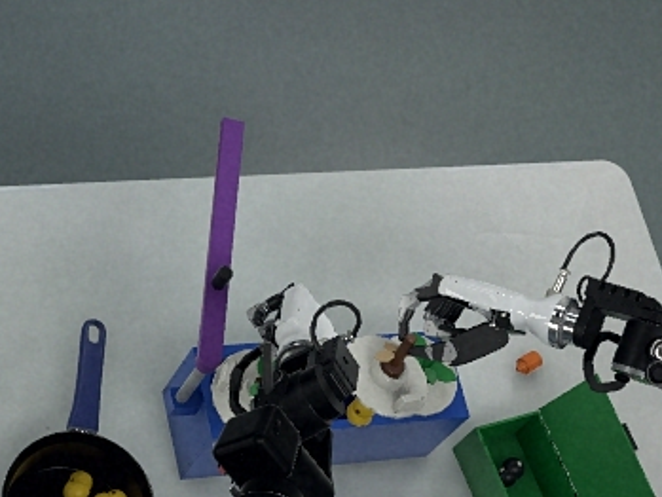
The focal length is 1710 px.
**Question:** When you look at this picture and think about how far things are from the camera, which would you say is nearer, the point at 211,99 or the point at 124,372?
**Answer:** the point at 124,372

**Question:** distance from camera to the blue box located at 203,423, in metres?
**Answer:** 1.93 metres

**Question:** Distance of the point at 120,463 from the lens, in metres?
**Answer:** 1.92 metres

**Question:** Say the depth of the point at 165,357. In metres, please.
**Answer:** 2.08 metres

